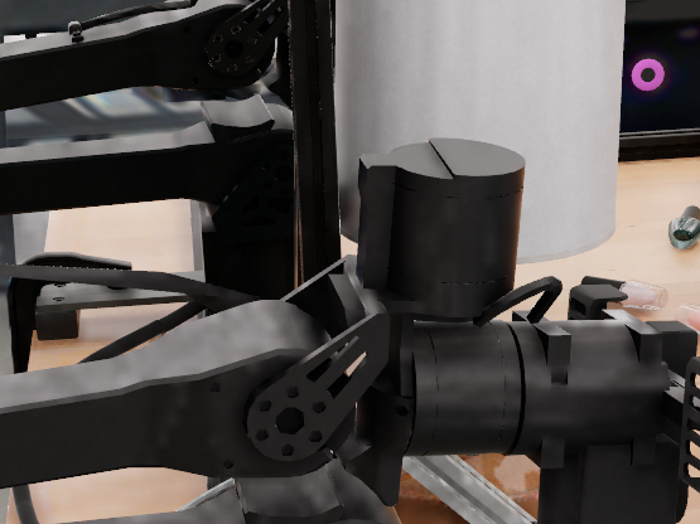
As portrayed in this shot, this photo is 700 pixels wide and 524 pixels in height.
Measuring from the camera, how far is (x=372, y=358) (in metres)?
0.991

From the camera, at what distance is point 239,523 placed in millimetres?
1050

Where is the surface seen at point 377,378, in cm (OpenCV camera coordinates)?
(1.2, 4.9, 103.0)

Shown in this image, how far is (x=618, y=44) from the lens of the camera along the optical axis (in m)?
1.299

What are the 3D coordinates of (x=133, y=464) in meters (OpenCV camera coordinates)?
(-0.088, 0.082, 1.012)

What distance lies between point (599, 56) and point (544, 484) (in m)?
0.306

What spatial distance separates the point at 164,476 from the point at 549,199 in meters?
0.332

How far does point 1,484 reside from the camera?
3.311ft

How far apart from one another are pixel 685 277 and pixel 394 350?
77.6cm

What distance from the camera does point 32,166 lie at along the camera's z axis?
5.232ft

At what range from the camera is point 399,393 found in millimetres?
1015

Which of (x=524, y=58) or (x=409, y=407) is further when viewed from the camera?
(x=524, y=58)

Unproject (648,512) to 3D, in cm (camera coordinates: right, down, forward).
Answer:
(12.7, 10.7, 104.9)

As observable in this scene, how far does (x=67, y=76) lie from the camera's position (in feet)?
5.181

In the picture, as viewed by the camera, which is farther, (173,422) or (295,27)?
(295,27)

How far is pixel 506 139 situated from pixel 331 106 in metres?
0.095

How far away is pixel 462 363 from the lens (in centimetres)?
101.6

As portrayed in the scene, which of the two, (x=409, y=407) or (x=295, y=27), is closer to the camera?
(x=409, y=407)

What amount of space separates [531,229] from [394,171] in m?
0.298

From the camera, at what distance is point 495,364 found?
1019 millimetres

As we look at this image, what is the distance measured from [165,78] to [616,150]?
37.6 centimetres
